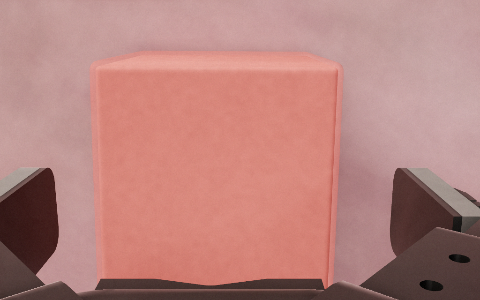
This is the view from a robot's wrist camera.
1. How far ahead of the fingertips is pixel (44, 148), measured along the gripper's pointing direction (cm)? Round it. Say it as you would aloud.
eight centimetres
2. Please find the distance between pixel (450, 66) and the gripper's fingertips. Report lengths in cm. Round it. Say it as you would aloud.
twelve centimetres
3. How deep is pixel (318, 42) relative to the fingertips, in the gripper's pointing direction (cm)? Round it. Say it as you would aloud.
eight centimetres
4. For pointing straight at pixel (318, 42), is the needed shift up or down in the camera frame?
up
5. Estimate how far pixel (318, 42) sits to the left or right of the gripper tips. Report lengths in cm. Round it. Say it as you would aloud.
four centimetres right
6. Which way should the end effector shift to line up with pixel (44, 148), left or right?
left
